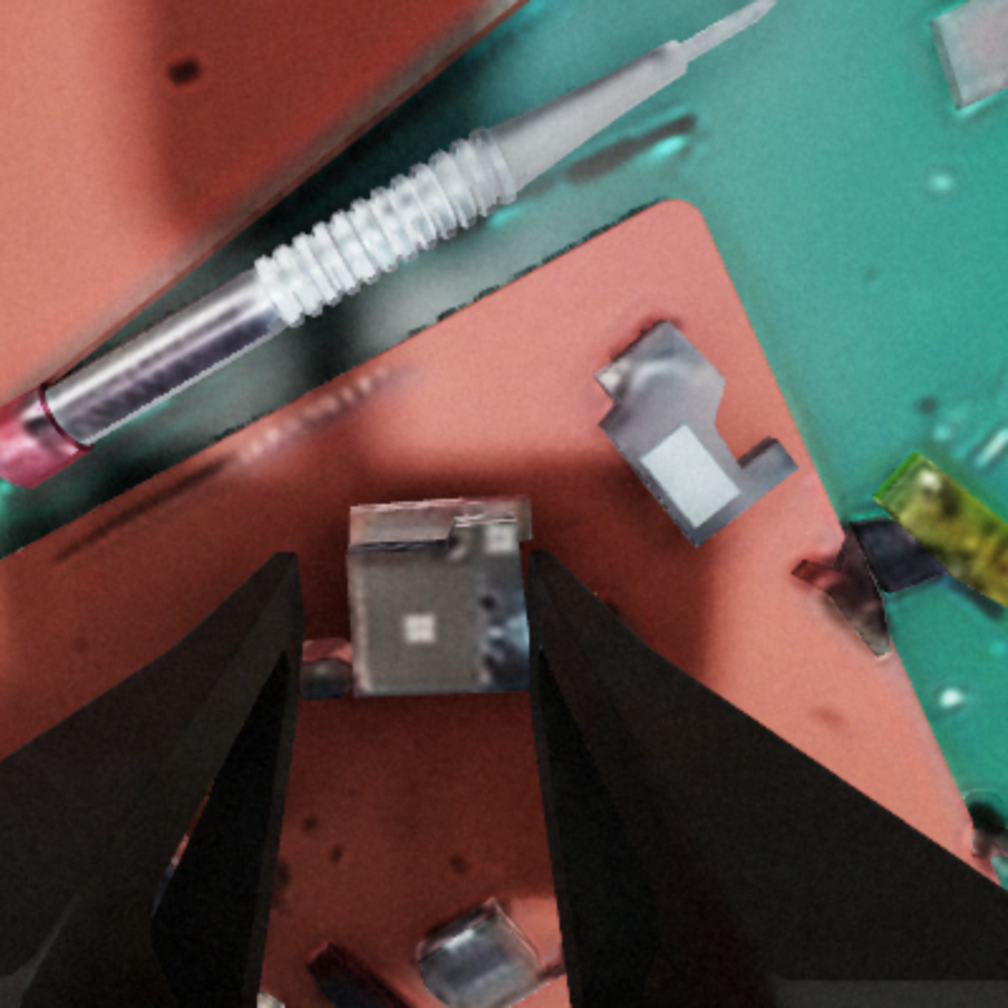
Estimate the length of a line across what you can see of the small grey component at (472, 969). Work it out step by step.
True size ~ 2.0 cm
Opposite edges: (431, 994), (526, 937)
Apparent size = sqrt((526 - 431)**2 + (994 - 937)**2) = 111 px
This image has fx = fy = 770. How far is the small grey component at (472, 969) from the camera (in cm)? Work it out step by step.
Distance = focal length * true size / apparent size = 770 * 2.0 / 111 = 13.9 cm
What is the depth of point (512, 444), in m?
0.119
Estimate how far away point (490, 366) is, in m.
0.116
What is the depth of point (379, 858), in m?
0.137
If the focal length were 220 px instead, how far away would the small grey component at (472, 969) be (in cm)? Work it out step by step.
Distance = focal length * true size / apparent size = 220 * 2.0 / 111 = 4.0 cm
